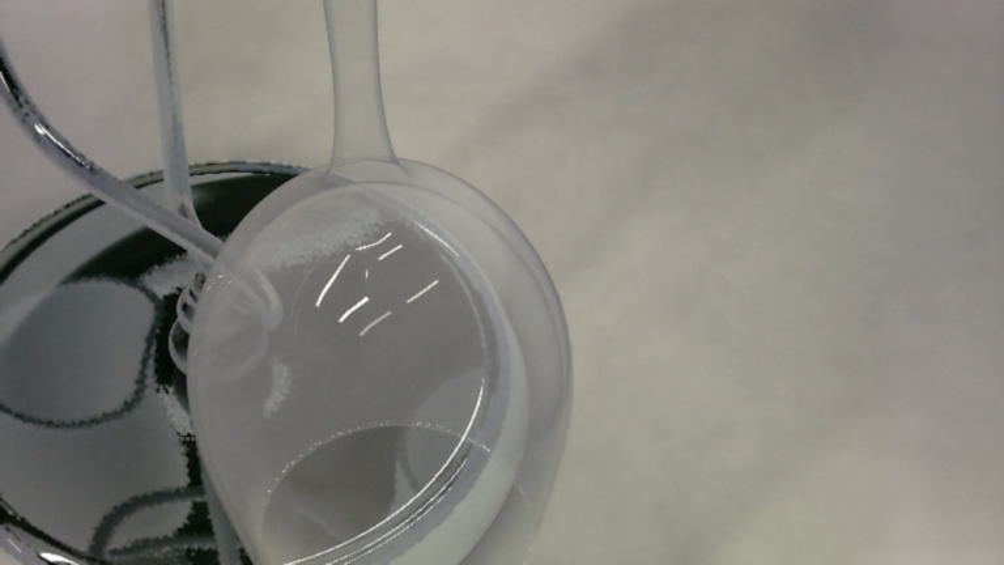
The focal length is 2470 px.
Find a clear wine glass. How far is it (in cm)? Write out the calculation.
Pixel: (332, 410)
Endpoints: (203, 282), (552, 282)
Span in the image = 552 - 203 = 349 px
True span ≈ 6.7 cm
Depth = focal length * true span / span in the image = 2470 * 6.7 / 349 = 47.4 cm
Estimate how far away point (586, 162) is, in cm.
68.2
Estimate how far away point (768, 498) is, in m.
0.604
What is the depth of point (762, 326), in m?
0.642
